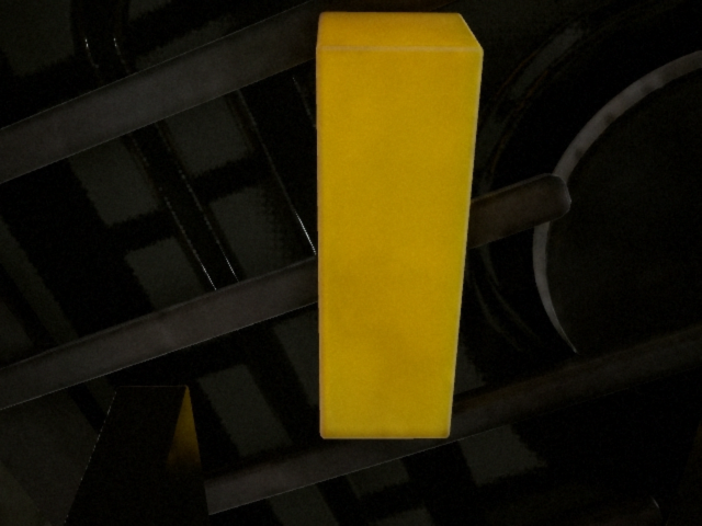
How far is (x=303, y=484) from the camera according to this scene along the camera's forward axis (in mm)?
209

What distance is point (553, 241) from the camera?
0.218 metres

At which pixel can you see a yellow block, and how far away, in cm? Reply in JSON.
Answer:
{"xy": [380, 255], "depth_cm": 14.7}

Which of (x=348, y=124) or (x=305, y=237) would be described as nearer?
(x=348, y=124)

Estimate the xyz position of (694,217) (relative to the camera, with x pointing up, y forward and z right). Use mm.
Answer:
(12, 214, 91)

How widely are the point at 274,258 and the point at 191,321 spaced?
51 mm

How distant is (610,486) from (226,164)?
0.188 m

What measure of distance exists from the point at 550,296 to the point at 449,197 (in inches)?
3.81

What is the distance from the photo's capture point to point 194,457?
8.1 centimetres

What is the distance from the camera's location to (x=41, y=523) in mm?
355

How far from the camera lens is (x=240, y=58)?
156 mm

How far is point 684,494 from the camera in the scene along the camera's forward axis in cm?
8.5

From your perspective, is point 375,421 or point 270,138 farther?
point 270,138

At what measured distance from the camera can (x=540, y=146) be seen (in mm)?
232

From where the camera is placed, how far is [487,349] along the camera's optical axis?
10.63 inches

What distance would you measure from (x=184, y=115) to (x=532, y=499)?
0.192 metres

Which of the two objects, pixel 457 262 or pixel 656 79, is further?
pixel 656 79

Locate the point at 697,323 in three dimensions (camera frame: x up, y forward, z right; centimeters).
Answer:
(-1.5, 19.4, 8.3)
